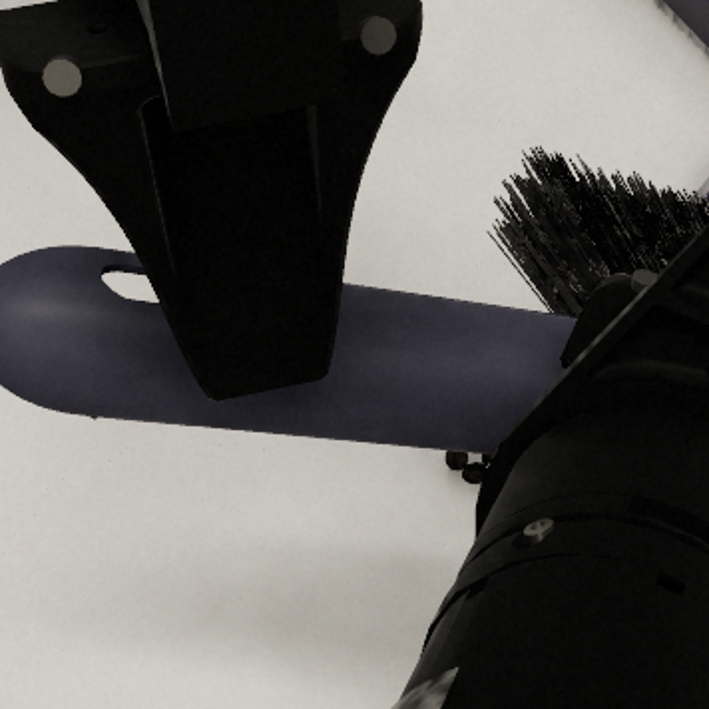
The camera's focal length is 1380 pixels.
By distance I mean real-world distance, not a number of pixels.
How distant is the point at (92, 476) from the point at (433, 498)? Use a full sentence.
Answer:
A straight line from the point at (433, 498) to the point at (92, 476) would be 12.3 centimetres long.
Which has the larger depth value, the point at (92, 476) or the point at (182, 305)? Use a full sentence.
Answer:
Looking at the point at (92, 476) and the point at (182, 305), the one further back is the point at (92, 476).
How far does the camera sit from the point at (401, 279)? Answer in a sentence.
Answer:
The camera's distance to the point at (401, 279) comes out to 51.7 centimetres.
